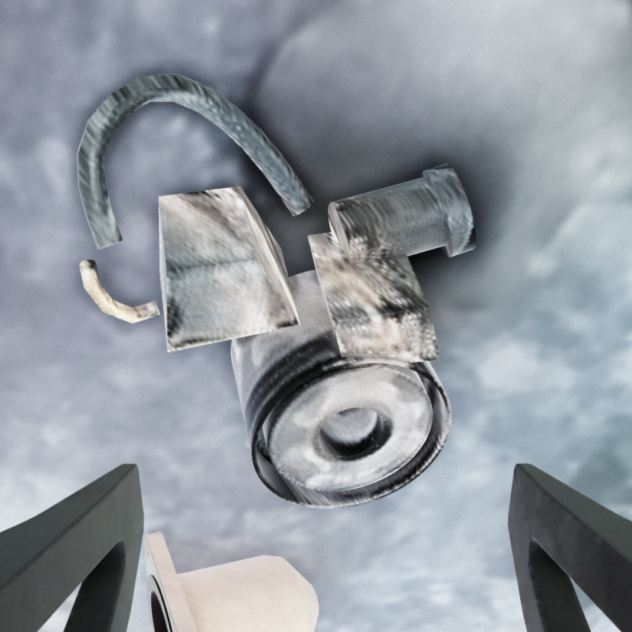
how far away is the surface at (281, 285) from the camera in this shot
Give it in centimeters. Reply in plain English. It's about 16.2cm away.
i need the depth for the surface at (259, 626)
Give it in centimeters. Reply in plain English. Estimated at 20.9cm.
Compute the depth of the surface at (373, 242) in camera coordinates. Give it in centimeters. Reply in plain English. That's 16.5cm.
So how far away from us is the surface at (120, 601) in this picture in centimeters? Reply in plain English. It's roughly 13.7cm from the lens.
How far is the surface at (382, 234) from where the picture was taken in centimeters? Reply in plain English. Depth: 16.5cm.
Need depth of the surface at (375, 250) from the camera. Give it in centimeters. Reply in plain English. Maybe 16.7cm.
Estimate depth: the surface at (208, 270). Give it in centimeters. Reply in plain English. Roughly 15.5cm from the viewpoint.
